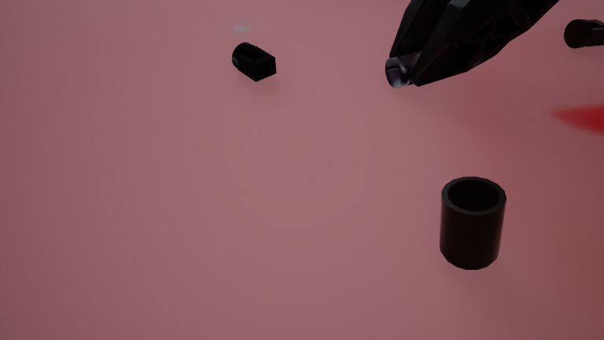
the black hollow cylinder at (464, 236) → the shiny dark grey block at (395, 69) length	8.8 cm
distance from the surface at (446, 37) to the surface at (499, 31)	1.9 cm
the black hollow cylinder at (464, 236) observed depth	12.3 cm
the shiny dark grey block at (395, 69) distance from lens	19.4 cm
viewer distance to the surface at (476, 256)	12.6 cm
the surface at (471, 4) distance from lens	17.5 cm
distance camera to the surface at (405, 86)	19.7 cm
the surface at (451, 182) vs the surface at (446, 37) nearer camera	the surface at (451, 182)
